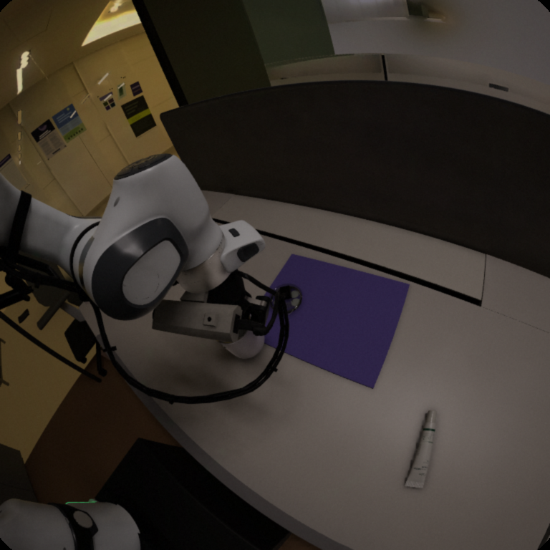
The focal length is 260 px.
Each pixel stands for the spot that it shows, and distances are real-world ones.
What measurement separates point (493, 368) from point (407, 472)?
26.5 centimetres

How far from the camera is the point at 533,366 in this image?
0.333 metres

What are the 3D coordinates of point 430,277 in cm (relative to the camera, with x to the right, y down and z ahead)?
(37.2, 0.6, 55.4)

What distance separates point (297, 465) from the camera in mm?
385

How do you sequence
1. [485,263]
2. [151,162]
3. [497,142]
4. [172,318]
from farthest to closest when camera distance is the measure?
[485,263] > [497,142] > [172,318] > [151,162]

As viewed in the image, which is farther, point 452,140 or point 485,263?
point 485,263

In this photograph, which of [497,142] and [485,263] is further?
[485,263]

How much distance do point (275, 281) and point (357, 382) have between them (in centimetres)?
33.1

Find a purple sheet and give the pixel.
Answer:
(360,336)

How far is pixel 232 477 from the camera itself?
0.392m

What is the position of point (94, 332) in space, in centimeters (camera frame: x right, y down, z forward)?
(-62.8, 20.1, 75.1)

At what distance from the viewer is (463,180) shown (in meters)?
0.457

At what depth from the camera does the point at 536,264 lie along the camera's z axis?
43.8 cm

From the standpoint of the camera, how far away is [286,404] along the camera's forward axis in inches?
18.49

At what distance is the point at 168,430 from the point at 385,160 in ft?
2.644

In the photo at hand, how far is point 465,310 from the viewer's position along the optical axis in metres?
0.472

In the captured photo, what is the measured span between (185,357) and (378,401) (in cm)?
45.2

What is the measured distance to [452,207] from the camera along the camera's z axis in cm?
52.4
